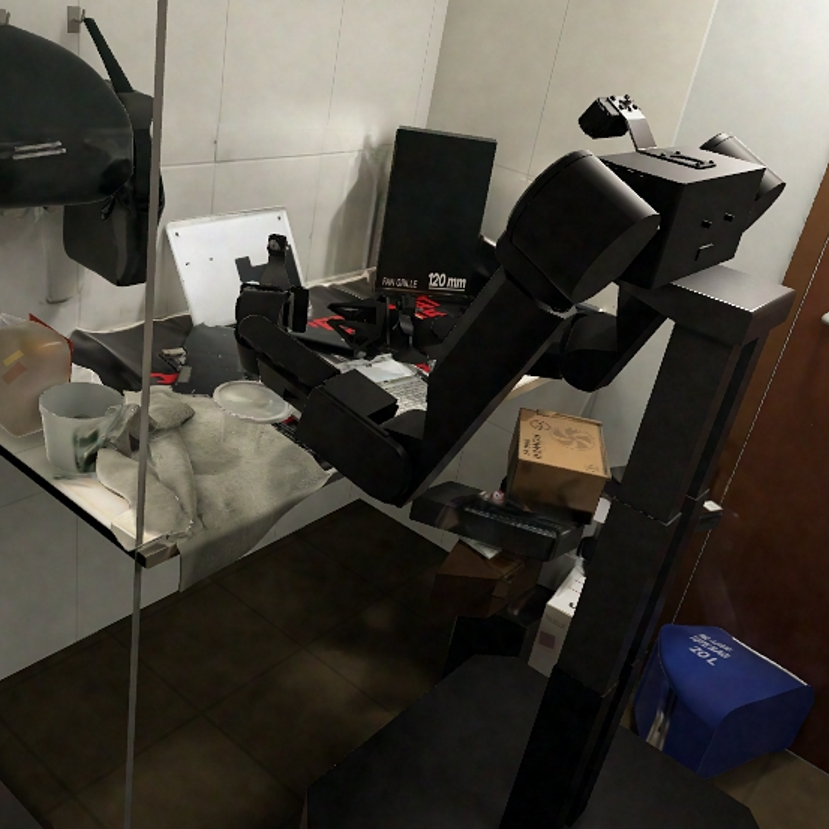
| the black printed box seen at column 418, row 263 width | 0.2 m. |
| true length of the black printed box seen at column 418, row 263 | 0.4 m. |
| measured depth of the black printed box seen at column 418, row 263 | 2.1 m. |
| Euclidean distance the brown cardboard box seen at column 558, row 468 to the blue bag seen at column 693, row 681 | 0.5 m. |
